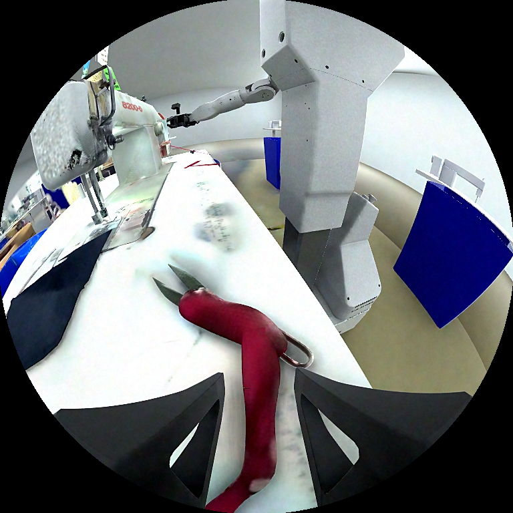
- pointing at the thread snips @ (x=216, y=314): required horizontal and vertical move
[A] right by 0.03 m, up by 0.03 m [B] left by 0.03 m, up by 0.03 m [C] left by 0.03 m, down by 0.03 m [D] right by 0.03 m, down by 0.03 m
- B
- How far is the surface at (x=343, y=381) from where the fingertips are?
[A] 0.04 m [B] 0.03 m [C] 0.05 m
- C
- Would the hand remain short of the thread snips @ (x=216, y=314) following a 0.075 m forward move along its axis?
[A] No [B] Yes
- A
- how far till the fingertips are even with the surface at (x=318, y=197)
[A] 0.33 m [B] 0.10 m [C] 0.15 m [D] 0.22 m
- A
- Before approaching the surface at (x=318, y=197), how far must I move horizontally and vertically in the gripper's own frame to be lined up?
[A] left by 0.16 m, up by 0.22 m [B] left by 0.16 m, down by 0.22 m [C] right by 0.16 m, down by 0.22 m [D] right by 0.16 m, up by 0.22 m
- D
